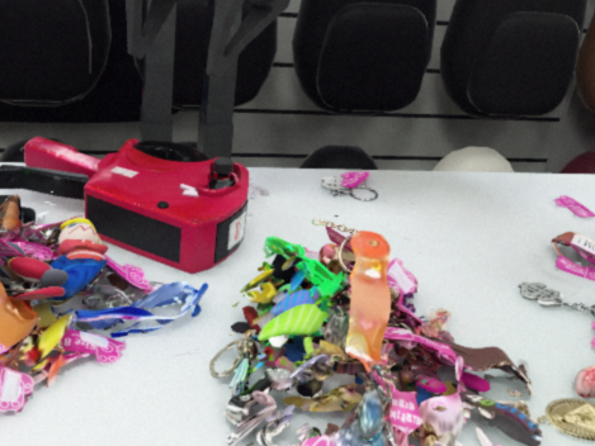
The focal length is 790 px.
The image puts the red price labeller @ column 138, row 186 at a depth of 65 cm.
The spot at pixel column 532, row 437 sits 51 cm from the camera.
The range offset of the spot at pixel column 402, row 276 beyond the spot at pixel column 372, row 241 is 10 cm.
The image puts the spot at pixel column 566, row 124 at a depth of 218 cm.
Of the spot at pixel column 388, row 74 and the spot at pixel column 282, row 370, the shallower in depth is the spot at pixel column 282, row 370.
The camera sees the spot at pixel column 574, row 157 at a depth of 215 cm.
